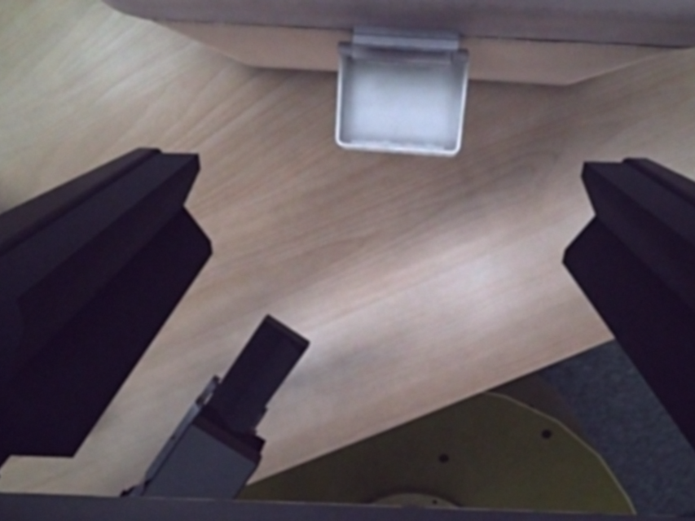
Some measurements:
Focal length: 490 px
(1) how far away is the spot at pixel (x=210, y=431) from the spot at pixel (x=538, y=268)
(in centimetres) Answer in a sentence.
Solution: From the spot at pixel (x=538, y=268) to the spot at pixel (x=210, y=431) it is 21.7 cm.
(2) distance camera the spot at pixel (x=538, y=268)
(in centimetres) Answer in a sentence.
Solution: The picture puts the spot at pixel (x=538, y=268) at a depth of 29.0 cm.
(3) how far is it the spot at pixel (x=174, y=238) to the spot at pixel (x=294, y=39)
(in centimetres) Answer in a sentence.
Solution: Going straight from the spot at pixel (x=174, y=238) to the spot at pixel (x=294, y=39) covers 12.2 cm.
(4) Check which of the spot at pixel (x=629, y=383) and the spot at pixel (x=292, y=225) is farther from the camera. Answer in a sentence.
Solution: When the spot at pixel (x=629, y=383) and the spot at pixel (x=292, y=225) are compared by camera distance, the farther is the spot at pixel (x=629, y=383).
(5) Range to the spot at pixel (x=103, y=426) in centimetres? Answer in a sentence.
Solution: From where the picture was taken, the spot at pixel (x=103, y=426) is about 34.8 cm away.
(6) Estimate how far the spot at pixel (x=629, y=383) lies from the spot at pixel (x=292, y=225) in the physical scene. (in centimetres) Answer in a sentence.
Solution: The straight-line distance between the spot at pixel (x=292, y=225) and the spot at pixel (x=629, y=383) is 90.0 cm.
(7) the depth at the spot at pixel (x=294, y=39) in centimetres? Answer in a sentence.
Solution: From where the picture was taken, the spot at pixel (x=294, y=39) is about 18.6 cm away.
